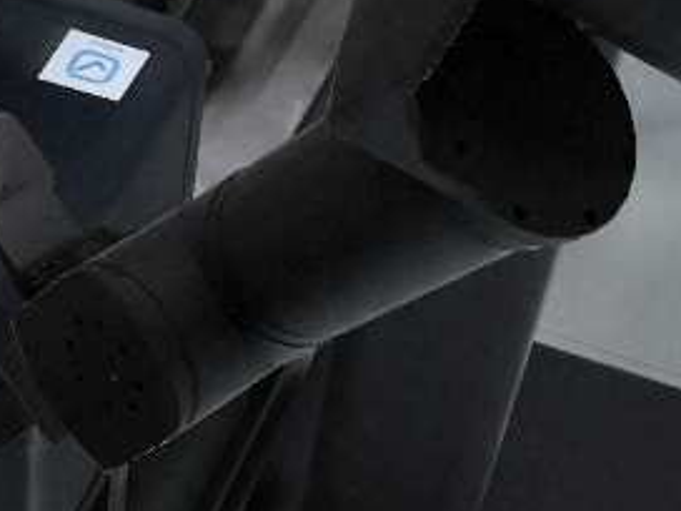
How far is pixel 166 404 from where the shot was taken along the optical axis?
70.6 cm

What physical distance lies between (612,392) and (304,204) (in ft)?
3.586

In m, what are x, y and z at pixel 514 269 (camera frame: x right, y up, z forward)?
(0.117, -0.009, 1.278)

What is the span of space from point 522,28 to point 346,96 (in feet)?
0.288

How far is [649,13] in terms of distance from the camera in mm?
563

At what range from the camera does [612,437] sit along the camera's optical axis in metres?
1.675

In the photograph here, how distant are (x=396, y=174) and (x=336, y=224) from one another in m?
0.040

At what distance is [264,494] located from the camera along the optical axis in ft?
5.223

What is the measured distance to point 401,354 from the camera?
1.365 metres

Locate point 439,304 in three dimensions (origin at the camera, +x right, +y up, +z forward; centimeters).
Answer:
(6.9, -3.4, 132.0)

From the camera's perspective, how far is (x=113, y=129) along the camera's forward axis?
42.24 inches

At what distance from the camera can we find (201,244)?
715mm

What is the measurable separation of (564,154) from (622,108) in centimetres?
3.4

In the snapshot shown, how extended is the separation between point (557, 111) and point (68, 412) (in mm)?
251

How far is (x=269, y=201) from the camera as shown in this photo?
26.68 inches

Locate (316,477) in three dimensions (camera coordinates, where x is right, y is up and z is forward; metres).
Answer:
(-0.019, -0.177, 1.498)

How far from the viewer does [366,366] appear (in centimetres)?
138.6
